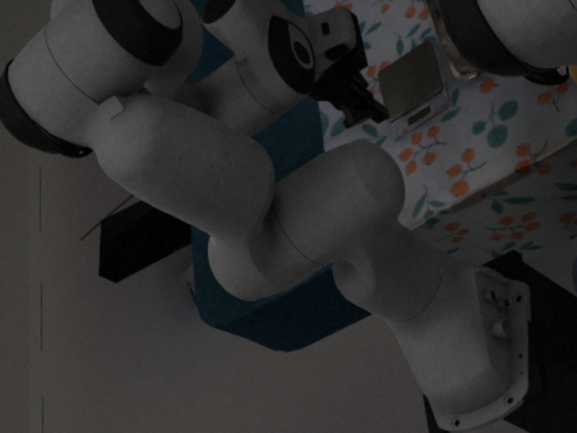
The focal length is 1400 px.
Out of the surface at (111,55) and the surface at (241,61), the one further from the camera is the surface at (241,61).
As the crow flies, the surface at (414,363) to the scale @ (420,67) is 0.5 metres.
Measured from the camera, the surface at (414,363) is 1.7 metres away.
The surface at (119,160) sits 1.4 metres from the camera.
